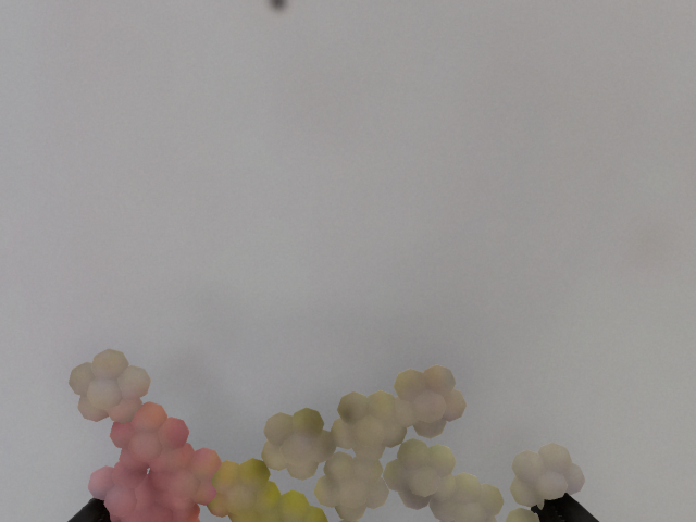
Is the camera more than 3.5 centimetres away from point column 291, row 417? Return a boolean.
true
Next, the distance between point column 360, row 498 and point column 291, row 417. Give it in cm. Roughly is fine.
roughly 2 centimetres
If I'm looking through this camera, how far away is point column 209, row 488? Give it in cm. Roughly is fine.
roughly 9 centimetres
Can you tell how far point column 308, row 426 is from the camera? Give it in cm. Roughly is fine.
roughly 8 centimetres
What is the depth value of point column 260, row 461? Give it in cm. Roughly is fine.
roughly 9 centimetres
